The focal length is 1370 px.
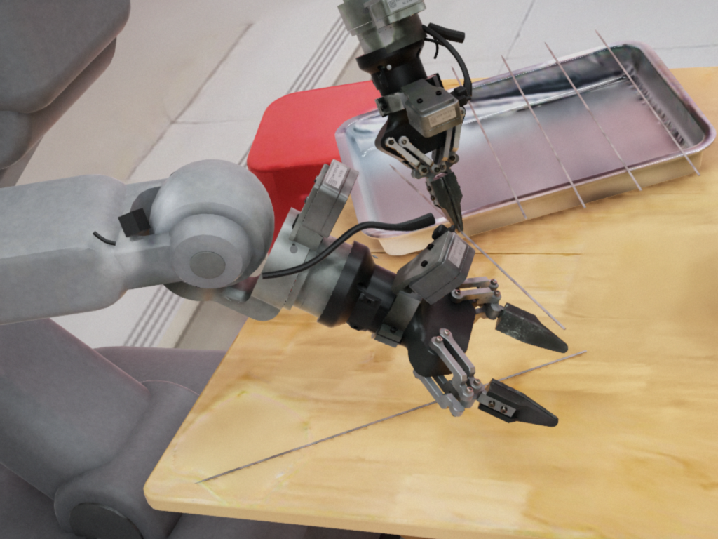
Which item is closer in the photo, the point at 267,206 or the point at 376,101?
the point at 267,206

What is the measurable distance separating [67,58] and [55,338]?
495 mm

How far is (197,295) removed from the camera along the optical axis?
1.063m

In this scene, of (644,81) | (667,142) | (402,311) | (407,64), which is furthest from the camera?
(644,81)

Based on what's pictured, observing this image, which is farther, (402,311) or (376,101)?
(376,101)

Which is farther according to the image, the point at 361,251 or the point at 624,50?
the point at 624,50

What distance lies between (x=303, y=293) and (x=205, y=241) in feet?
0.281

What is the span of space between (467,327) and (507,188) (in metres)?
0.516

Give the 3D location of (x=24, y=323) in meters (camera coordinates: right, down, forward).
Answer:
(-0.403, 0.065, 1.656)

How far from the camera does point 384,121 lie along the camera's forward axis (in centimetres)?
168.2

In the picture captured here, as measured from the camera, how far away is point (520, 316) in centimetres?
109.8

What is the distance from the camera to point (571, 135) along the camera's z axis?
161.1 cm

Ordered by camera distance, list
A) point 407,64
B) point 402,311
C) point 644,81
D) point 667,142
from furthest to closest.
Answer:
1. point 644,81
2. point 667,142
3. point 407,64
4. point 402,311

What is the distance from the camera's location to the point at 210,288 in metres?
1.033

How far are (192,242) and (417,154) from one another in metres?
0.389

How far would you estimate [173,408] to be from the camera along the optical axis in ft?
5.527

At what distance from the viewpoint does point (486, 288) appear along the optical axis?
1094 millimetres

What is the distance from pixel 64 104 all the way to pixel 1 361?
0.403m

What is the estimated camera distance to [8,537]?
1680mm

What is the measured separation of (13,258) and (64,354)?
0.663m

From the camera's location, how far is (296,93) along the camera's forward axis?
2.382 m

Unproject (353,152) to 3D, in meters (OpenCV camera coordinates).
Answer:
(-0.006, -0.141, 1.656)

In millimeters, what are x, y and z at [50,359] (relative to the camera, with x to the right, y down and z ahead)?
(-370, 108, 1646)
